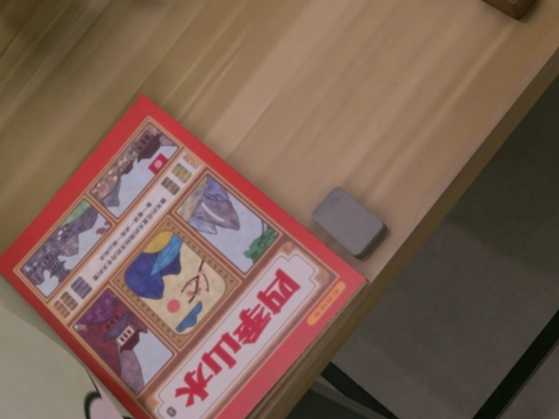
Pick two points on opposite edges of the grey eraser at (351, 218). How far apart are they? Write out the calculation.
True span ≈ 2.5 cm
Endpoints: (334, 238), (363, 205)
Span in the image = sqrt((363 - 334)^2 + (238 - 205)^2) = 44 px
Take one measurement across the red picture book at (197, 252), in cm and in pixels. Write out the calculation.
True span ≈ 14.7 cm
Endpoints: (95, 375), (254, 185)
Span in the image = sqrt((254 - 95)^2 + (375 - 185)^2) = 248 px
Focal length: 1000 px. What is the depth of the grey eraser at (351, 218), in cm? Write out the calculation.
Distance = focal length * true span / span in the image = 1000 * 2.5 / 44 = 56.8 cm
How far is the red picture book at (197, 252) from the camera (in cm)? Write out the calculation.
Distance = focal length * true span / span in the image = 1000 * 14.7 / 248 = 59.3 cm
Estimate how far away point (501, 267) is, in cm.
130.7
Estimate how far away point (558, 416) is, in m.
1.228
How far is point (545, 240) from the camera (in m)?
1.297
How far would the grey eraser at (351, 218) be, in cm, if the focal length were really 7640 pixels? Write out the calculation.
Distance = focal length * true span / span in the image = 7640 * 2.5 / 44 = 434.1 cm
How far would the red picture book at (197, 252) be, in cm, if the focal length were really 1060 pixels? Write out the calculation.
Distance = focal length * true span / span in the image = 1060 * 14.7 / 248 = 62.8 cm
